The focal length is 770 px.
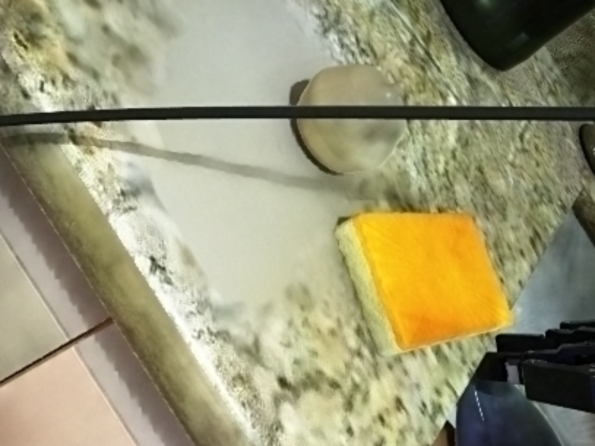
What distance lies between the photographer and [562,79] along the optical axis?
773mm

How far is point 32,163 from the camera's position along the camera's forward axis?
11.51 inches

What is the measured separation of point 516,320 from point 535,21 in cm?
30.0

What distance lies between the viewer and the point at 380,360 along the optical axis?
1.220ft

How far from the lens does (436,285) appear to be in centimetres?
40.0

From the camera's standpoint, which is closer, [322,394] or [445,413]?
[322,394]

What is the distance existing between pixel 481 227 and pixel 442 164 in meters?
0.05

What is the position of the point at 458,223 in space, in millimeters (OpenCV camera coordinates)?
(92, 0, 447)

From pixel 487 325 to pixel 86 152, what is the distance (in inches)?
9.46

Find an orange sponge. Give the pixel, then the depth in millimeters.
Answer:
[423, 277], 395 millimeters

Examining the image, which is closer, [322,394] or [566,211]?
[322,394]

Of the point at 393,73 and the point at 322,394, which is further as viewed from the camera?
the point at 393,73

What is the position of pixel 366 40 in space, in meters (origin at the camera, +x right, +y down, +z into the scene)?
(0.045, -0.119, 0.502)

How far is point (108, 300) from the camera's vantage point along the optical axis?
11.85 inches

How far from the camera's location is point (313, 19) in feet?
1.52

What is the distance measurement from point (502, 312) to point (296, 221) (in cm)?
14.5

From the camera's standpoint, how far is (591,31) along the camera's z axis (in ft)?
2.48

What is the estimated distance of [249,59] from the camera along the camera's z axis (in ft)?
1.30
